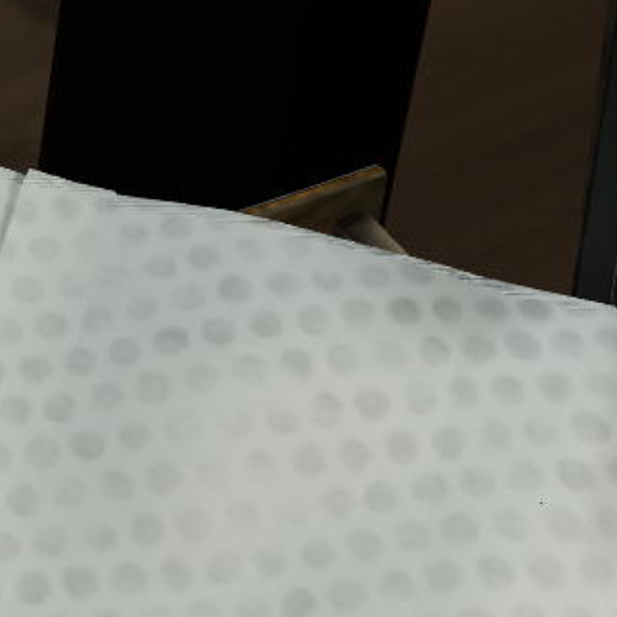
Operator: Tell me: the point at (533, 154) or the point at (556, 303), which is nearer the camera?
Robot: The closer one is the point at (556, 303).
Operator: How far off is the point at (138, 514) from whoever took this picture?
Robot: It's 20.8 inches away.
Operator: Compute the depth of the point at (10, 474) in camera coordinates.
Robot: 20.9 inches from the camera.
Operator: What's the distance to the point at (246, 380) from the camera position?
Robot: Depth: 21.1 inches.
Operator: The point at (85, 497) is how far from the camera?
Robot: Estimated at 20.8 inches.
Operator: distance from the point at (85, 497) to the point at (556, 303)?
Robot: Somewhere around 2.6 inches.
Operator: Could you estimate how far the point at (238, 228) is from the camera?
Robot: Maybe 21.6 inches.
